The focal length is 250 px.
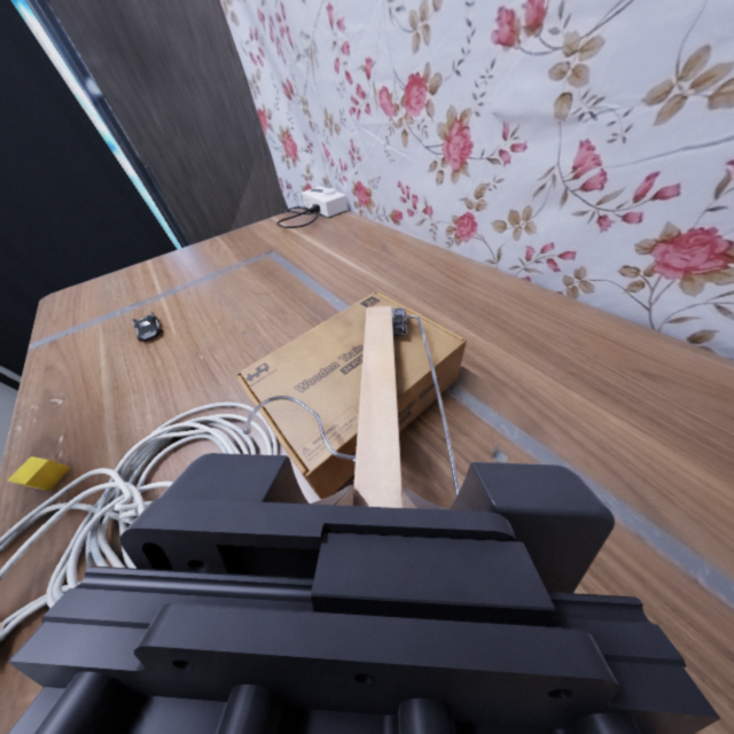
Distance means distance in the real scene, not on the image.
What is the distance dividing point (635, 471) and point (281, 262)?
2.082 ft

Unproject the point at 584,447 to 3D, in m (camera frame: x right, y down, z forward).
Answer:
(0.212, 0.079, 0.246)

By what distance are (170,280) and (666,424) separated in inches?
32.56

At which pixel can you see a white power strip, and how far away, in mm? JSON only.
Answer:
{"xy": [327, 204], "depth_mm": 677}

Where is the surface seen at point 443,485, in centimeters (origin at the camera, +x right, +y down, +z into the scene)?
(7.1, 11.1, 23.6)

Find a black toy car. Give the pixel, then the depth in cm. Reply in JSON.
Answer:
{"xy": [143, 333], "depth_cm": 41.5}

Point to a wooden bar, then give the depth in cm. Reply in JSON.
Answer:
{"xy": [374, 478], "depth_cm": 15.2}

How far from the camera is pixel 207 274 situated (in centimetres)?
55.3

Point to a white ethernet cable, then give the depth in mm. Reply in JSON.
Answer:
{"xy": [85, 532], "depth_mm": 215}

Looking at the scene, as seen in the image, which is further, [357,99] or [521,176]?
[357,99]

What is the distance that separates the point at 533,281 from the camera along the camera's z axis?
42.9 cm

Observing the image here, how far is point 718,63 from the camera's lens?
218 mm

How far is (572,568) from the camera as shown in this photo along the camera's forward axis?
0.151 feet

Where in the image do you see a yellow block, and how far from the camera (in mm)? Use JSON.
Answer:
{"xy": [39, 476], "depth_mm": 260}

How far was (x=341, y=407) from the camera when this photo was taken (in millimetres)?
223

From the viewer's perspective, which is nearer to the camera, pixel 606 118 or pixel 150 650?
pixel 150 650

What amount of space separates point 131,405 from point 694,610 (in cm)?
57.1

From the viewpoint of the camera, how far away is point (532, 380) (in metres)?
0.30

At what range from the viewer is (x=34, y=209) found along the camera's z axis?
113.5 centimetres

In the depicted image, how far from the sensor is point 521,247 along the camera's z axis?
16.31 inches

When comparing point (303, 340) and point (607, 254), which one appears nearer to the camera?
point (303, 340)

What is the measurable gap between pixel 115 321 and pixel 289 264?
1.111 feet
